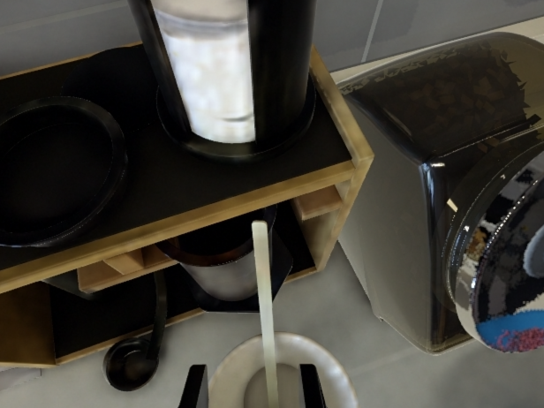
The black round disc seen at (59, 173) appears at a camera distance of 162 mm.
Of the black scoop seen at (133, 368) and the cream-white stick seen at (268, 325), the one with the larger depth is the black scoop.
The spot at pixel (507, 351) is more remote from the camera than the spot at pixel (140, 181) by 39 mm.
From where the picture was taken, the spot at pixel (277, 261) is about 310 mm away.
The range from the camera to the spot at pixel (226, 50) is 116 mm.
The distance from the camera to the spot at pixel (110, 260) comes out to 163 mm.
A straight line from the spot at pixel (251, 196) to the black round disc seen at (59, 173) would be 87 mm long.
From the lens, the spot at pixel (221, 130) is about 154 mm away.
